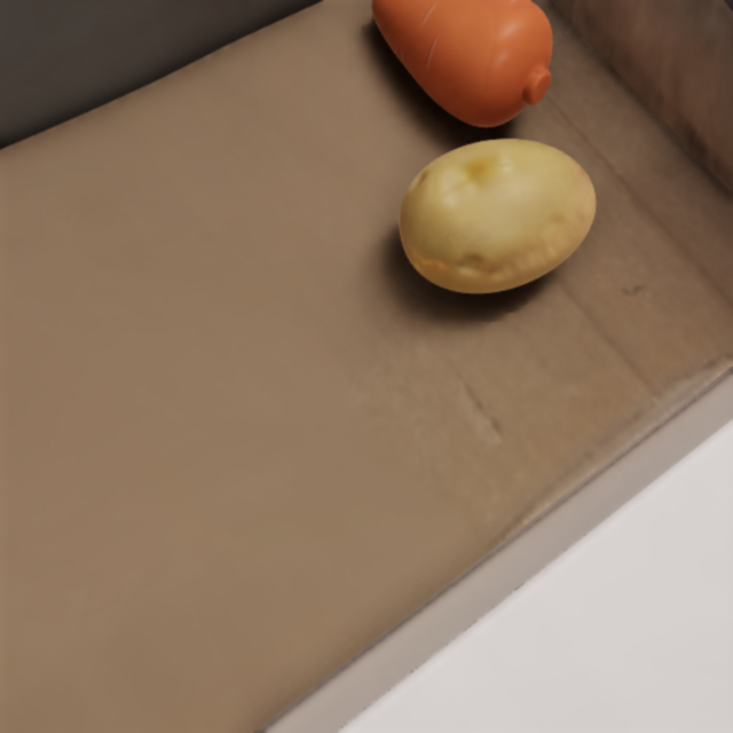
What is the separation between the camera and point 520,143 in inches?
6.93

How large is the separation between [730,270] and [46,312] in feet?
0.568

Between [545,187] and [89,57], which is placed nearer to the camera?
[545,187]

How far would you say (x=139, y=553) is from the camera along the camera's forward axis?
0.165 meters

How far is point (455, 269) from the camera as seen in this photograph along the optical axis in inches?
6.86

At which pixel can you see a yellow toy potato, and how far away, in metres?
(522, 202), 0.168 metres

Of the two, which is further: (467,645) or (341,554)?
(341,554)

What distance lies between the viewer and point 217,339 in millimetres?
186

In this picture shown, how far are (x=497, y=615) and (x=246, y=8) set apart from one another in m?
0.185

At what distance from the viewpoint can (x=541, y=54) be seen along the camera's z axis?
7.62 inches

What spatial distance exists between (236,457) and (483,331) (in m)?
0.066

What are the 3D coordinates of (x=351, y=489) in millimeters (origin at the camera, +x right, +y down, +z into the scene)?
(-3, 27, 177)

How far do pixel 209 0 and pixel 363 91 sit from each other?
4.5cm

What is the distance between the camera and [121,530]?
16.6 cm

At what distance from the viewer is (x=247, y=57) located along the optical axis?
0.705 feet

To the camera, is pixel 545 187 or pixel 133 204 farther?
pixel 133 204

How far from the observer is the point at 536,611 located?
76mm

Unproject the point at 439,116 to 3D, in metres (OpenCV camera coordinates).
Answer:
(0.020, -0.068, 0.215)
